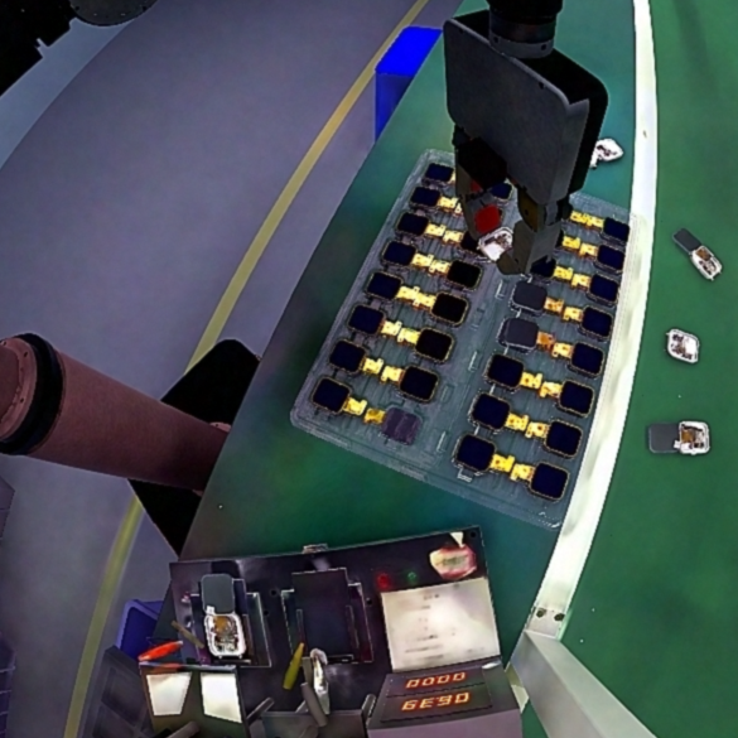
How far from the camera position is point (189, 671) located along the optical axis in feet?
0.940

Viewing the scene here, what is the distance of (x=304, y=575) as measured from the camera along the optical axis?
1.262ft

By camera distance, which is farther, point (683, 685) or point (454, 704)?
point (683, 685)

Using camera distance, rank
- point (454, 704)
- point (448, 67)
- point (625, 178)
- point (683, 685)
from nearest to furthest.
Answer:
1. point (454, 704)
2. point (448, 67)
3. point (683, 685)
4. point (625, 178)

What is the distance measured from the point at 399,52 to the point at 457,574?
4.546 feet

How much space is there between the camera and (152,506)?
1045mm

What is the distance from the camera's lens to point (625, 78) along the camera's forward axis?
643 millimetres

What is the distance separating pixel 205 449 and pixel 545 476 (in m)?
0.658

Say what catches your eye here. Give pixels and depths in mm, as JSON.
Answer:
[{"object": "watch", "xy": [217, 589], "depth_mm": 383}, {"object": "clear plastic tray", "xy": [400, 420], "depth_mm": 502}, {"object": "white rail", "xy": [642, 198], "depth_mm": 553}]

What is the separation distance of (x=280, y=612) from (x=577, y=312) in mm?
465

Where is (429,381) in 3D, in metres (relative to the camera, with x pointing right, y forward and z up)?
(0.068, 0.504, -0.014)

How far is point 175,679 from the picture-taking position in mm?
285

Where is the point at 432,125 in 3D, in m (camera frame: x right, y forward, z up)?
(0.099, 0.650, 0.389)

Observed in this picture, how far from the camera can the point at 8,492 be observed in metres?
1.367

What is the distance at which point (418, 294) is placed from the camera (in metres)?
0.541

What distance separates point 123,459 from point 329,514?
37.0 cm

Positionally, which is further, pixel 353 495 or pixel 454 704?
pixel 353 495

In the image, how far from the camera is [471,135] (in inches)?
14.33
